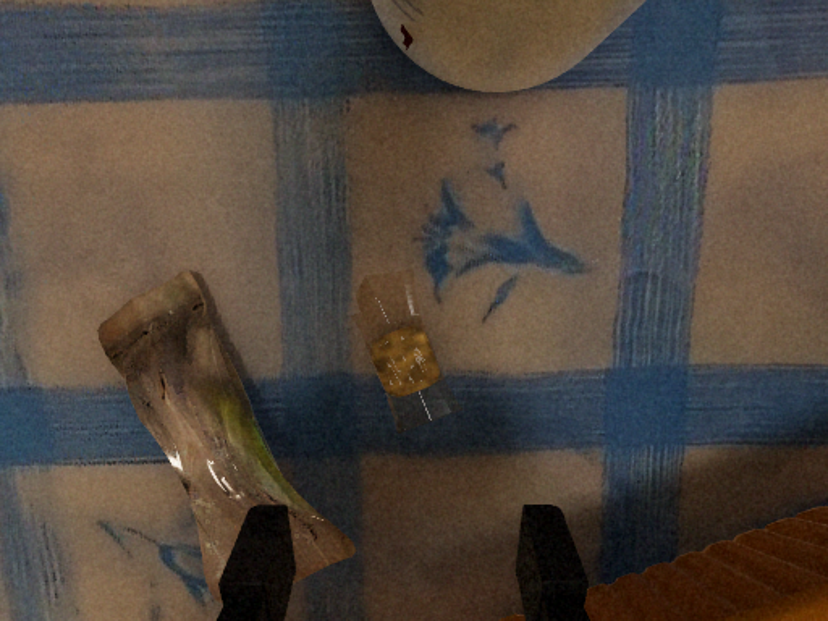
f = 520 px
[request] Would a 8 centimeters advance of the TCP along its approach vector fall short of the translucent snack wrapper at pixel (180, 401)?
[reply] no
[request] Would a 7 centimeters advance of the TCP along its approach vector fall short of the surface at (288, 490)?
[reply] no
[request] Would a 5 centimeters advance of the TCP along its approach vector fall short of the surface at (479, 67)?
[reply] yes
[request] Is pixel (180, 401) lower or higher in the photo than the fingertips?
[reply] higher
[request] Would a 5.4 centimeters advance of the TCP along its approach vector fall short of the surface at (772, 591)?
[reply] no
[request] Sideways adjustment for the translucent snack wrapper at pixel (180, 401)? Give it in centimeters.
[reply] left: 6.8 centimeters
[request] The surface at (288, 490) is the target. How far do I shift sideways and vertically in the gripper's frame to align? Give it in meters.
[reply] left: 0.037 meters and down: 0.033 meters
